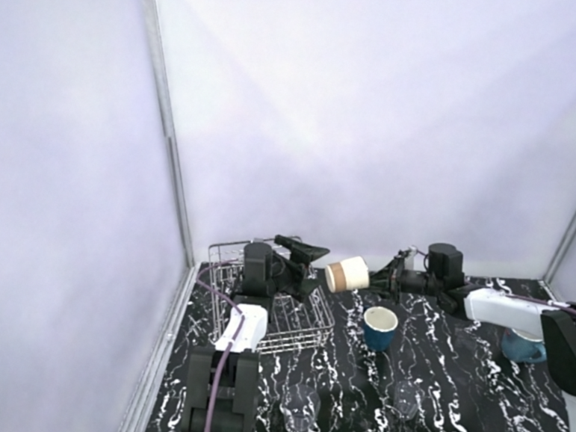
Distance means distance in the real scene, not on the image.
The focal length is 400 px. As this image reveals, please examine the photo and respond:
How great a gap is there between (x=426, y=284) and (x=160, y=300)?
74.3 cm

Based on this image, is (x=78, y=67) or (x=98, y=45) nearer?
(x=78, y=67)

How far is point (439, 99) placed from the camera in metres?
1.115

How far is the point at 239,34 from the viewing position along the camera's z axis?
3.419ft

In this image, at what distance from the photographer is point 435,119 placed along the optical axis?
3.756 feet

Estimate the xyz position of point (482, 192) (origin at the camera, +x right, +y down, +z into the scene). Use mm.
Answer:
(581, -69, 1259)

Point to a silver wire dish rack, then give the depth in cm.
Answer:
(291, 332), 99.6 cm

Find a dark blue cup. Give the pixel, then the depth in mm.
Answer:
(380, 337), 1043 mm

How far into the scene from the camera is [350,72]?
1085mm

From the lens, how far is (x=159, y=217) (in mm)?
1143

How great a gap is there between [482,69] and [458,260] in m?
0.516

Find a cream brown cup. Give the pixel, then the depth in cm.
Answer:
(344,271), 93.3 cm

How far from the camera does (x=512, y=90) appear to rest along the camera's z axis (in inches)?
43.25

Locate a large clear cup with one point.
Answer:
(299, 400)

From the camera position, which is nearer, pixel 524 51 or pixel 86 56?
pixel 86 56

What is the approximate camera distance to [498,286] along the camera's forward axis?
1331 millimetres

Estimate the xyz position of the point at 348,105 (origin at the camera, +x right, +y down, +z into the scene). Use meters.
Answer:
(0.163, -0.303, 1.132)

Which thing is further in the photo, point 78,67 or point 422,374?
point 422,374

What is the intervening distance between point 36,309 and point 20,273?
0.244ft

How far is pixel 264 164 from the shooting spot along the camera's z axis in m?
1.236

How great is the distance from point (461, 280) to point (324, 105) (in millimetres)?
573
